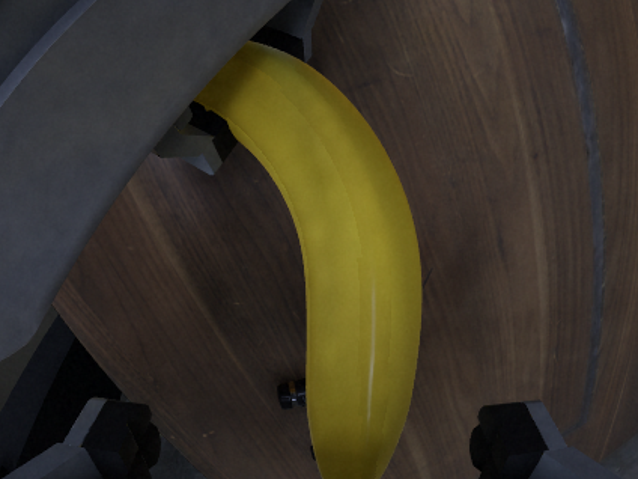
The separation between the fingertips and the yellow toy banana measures 5 cm.
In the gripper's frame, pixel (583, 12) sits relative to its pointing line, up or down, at 16 cm up.
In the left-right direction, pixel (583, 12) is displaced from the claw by 22 cm to the right.
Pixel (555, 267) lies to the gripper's right.
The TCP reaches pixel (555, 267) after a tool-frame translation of 23 cm to the right, 7 cm down and 25 cm forward.
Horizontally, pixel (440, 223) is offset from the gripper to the right.
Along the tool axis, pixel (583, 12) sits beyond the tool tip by 24 cm.
